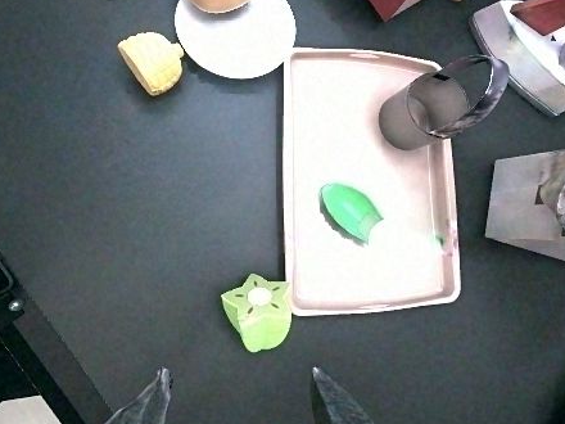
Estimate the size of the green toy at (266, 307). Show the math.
True size ~ 4.4 cm
Edges: (234, 327), (290, 294)
Size in pixels = sqrt((290 - 234)**2 + (327 - 294)**2) = 65 px
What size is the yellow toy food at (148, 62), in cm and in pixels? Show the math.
True size ~ 3.8 cm
Edges: (133, 73), (176, 43)
Size in pixels = sqrt((176 - 133)**2 + (73 - 43)**2) = 52 px
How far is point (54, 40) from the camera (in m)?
0.174
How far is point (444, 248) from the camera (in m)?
0.196
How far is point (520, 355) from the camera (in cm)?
20.4
